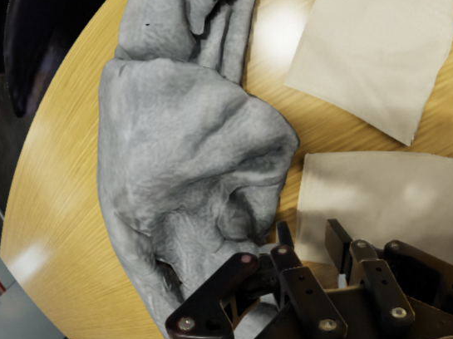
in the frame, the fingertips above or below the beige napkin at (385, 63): below
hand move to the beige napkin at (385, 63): 54 mm to the right, 119 mm up, 5 mm forward
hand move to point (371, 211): 56 mm to the right, 8 mm up, 15 mm forward
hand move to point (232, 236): 51 mm to the left, 6 mm down, 8 mm forward
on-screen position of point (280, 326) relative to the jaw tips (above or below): below
